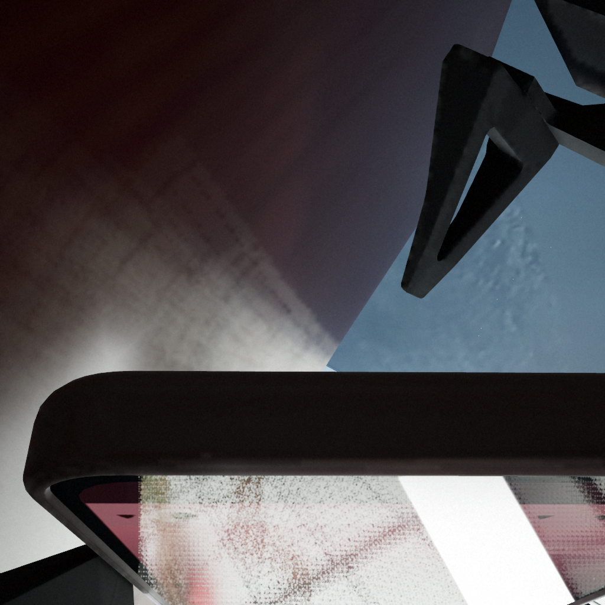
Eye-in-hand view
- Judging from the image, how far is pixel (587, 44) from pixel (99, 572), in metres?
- 0.207 m
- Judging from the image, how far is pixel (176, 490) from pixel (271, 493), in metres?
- 0.008 m
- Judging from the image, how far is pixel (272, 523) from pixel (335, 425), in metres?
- 0.021 m
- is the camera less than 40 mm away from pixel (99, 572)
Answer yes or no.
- no
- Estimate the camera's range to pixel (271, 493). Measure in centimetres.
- 6.2 cm
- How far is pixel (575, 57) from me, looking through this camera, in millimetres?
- 232 mm
